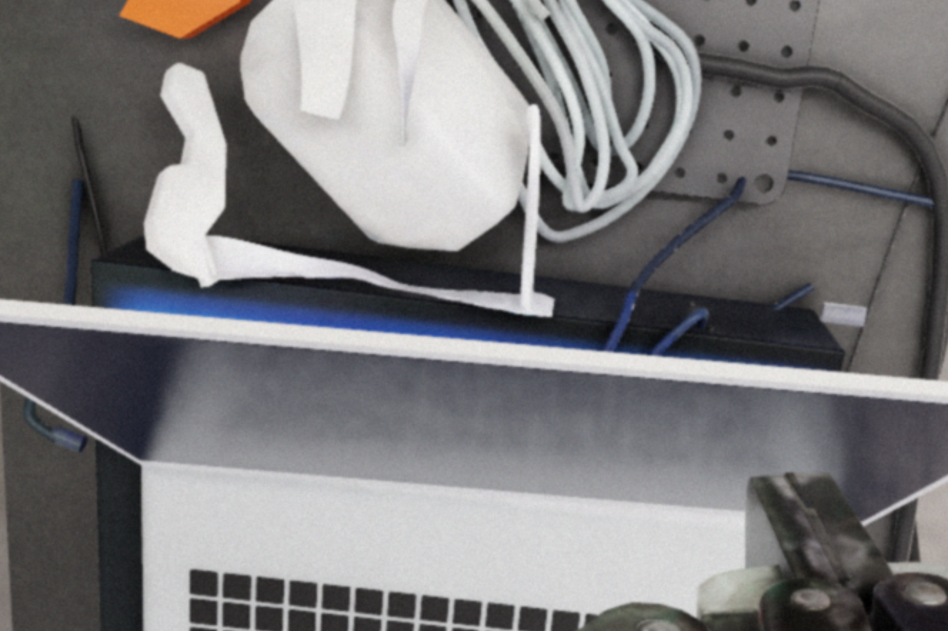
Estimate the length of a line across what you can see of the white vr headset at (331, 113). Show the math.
Actual size ~ 20.1 cm
Edge pixels: (162, 98), (539, 132)
Size in the image = sqrt((539 - 162)**2 + (132 - 98)**2) = 379 px
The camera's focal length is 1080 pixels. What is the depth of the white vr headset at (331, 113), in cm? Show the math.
Depth = focal length * actual size / size in the image = 1080 * 20.1 / 379 = 57.3 cm
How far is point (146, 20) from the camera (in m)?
0.606
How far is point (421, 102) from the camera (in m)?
0.540
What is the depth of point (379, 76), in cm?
53.5
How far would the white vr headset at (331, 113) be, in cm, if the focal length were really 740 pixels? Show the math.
Depth = focal length * actual size / size in the image = 740 * 20.1 / 379 = 39.2 cm
